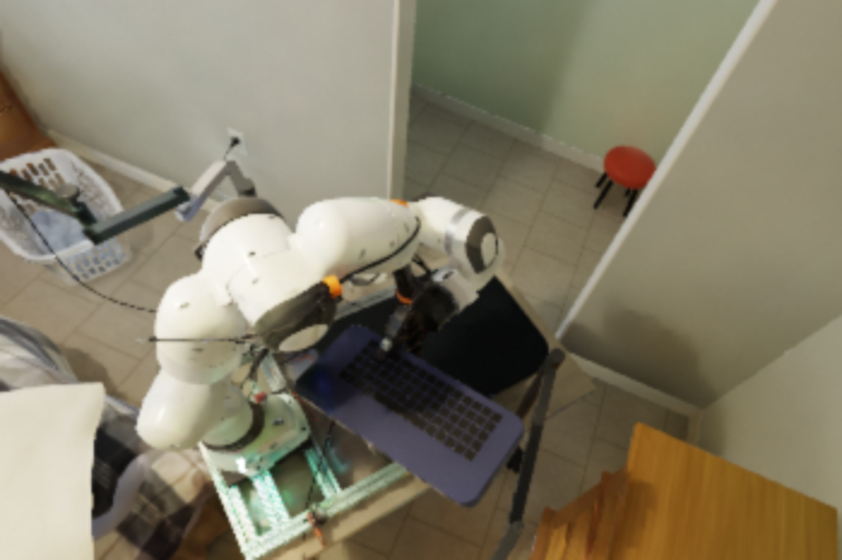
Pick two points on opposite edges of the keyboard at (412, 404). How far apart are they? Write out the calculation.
True size ~ 16.8 cm
Endpoints: (381, 451), (437, 369)
Apparent size = sqrt((437 - 381)**2 + (451 - 369)**2) = 99 px
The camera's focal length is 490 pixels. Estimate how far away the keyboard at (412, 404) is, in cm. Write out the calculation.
Distance from the camera = focal length * true size / apparent size = 490 * 16.8 / 99 = 83.2 cm
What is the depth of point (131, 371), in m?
1.97
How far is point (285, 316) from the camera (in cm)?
60.8
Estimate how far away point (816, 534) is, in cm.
118.2
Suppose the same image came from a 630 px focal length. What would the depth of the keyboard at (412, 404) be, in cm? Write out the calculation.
Distance from the camera = focal length * true size / apparent size = 630 * 16.8 / 99 = 106.9 cm
